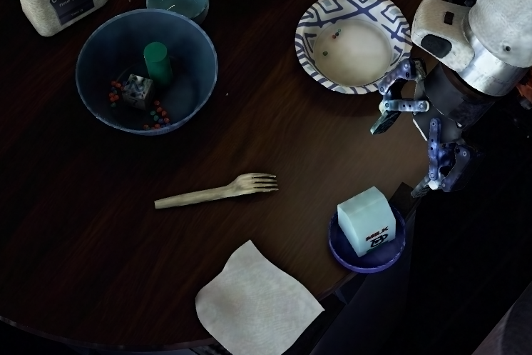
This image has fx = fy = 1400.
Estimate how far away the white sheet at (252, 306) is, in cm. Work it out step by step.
Real size ~ 12.1 cm
Opposite edges: (218, 274), (293, 343)
Size in pixels = sqrt((293 - 218)**2 + (343 - 274)**2) = 102 px
Depth = focal length * real size / size in pixels = 1400 * 12.1 / 102 = 166.1 cm
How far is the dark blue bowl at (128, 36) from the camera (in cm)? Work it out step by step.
Real size ~ 16.9 cm
Opposite edges: (98, 119), (194, 22)
Size in pixels = sqrt((194 - 98)**2 + (119 - 22)**2) = 136 px
Depth = focal length * real size / size in pixels = 1400 * 16.9 / 136 = 174.0 cm
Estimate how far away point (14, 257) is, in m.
1.669
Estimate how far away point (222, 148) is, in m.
1.738
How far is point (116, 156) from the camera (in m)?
1.731
